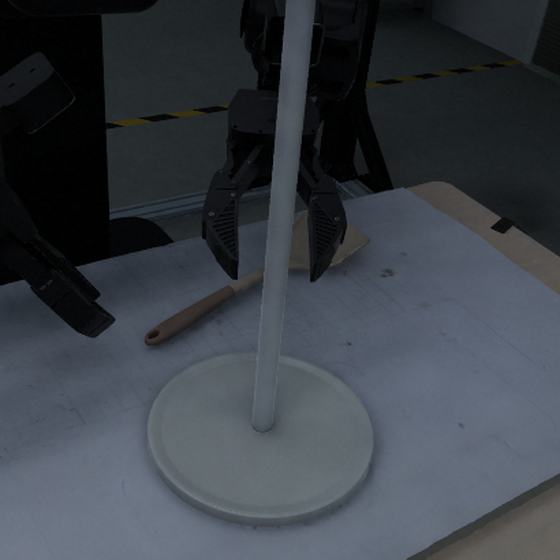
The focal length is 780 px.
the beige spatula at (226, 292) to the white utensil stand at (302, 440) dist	22.3 cm
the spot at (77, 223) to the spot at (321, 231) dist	64.9 cm
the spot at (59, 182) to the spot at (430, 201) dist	54.5 cm
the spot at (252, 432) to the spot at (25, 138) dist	58.8 cm
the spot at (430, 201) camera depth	117.5 cm
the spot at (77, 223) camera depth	119.7 cm
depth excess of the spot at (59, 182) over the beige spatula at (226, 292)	27.5 cm
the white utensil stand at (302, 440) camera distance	70.8 cm
